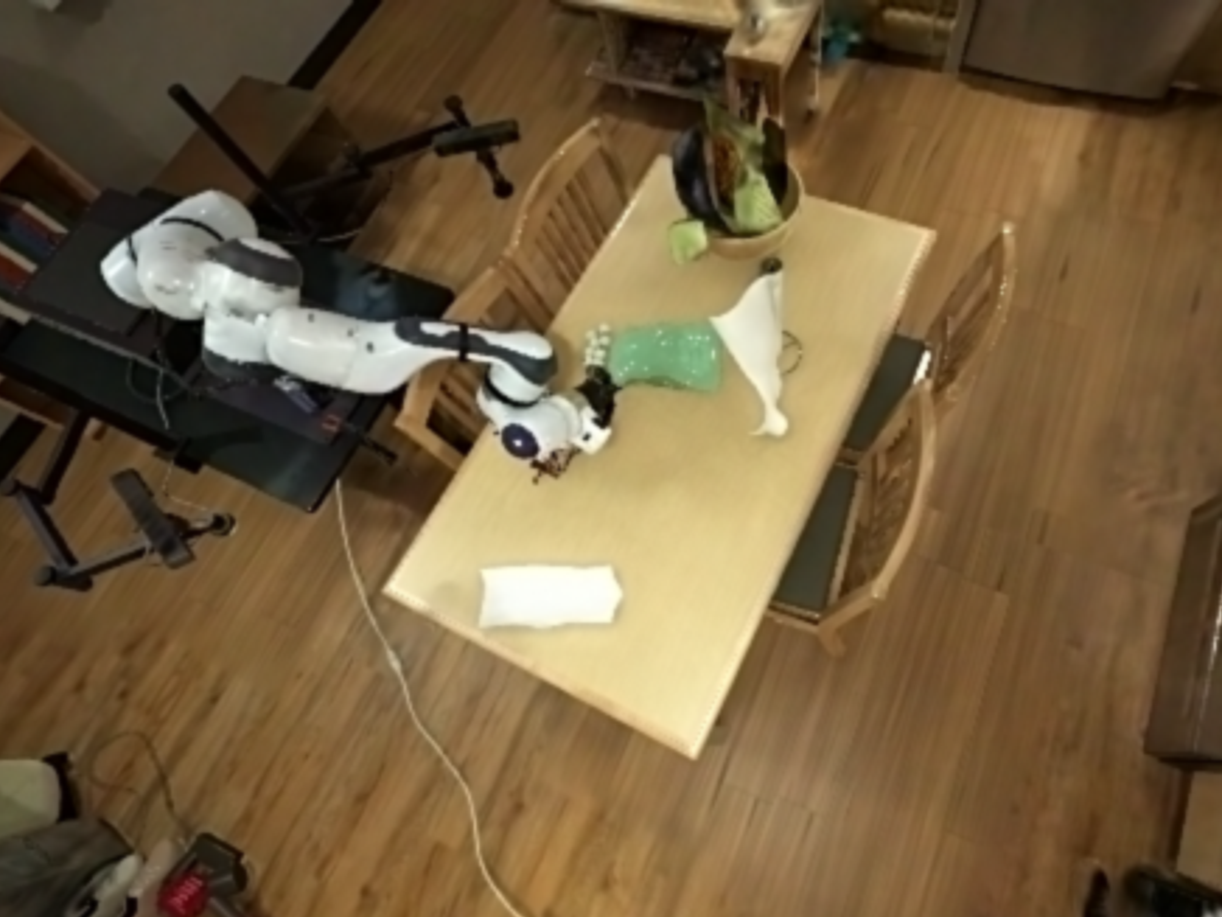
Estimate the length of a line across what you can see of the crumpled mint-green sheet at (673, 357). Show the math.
Physical size ~ 23.4 cm
Edges: (611, 357), (719, 357)
Apparent size = 719 - 611 = 108 px
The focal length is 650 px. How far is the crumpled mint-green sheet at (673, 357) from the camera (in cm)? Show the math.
Depth = focal length * physical size / apparent size = 650 * 23.4 / 108 = 140.8 cm
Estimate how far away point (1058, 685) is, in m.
1.869
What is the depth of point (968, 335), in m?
1.517
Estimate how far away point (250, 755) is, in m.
2.066
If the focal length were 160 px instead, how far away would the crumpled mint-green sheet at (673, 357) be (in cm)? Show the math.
Depth = focal length * physical size / apparent size = 160 * 23.4 / 108 = 34.7 cm
